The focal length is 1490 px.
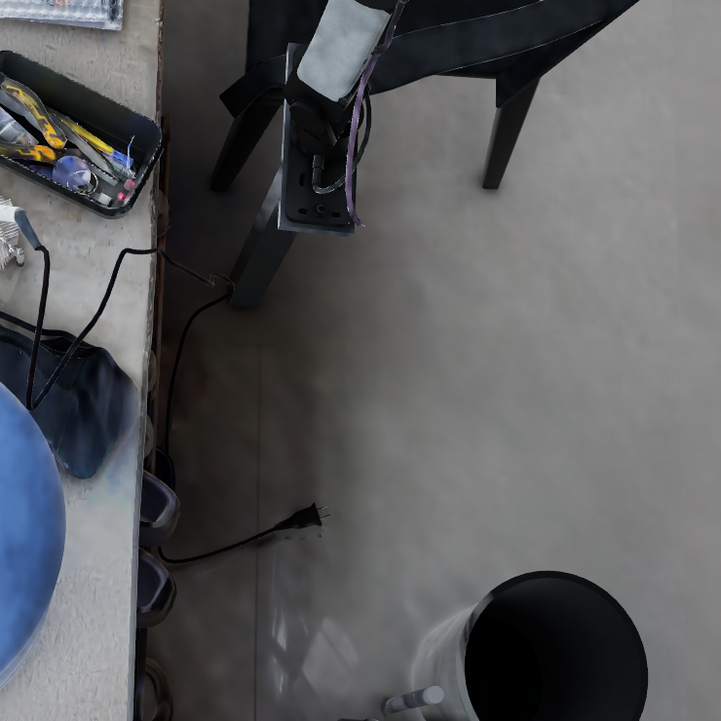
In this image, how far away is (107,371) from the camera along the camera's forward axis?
1449mm

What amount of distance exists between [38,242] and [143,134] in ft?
0.914

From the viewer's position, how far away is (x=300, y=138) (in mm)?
1556

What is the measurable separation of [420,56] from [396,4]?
48.0 centimetres

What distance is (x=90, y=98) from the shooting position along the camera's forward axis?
1.513 metres

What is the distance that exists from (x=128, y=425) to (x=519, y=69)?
69.9 cm

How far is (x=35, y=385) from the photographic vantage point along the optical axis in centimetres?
140.8

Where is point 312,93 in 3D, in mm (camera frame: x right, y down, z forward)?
(-47, -259, 1446)

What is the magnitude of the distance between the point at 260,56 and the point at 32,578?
911 mm

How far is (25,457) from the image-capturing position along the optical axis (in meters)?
1.073

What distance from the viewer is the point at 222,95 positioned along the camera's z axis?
1.784m

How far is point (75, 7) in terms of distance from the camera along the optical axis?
1.548 m

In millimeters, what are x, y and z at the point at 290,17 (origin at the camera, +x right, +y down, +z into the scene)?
(-85, -417, 1814)

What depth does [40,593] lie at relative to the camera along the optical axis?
3.521ft

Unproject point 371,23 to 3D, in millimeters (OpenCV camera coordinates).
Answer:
(9, -293, 1301)

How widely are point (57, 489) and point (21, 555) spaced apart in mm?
70

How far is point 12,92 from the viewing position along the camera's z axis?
148.4 centimetres
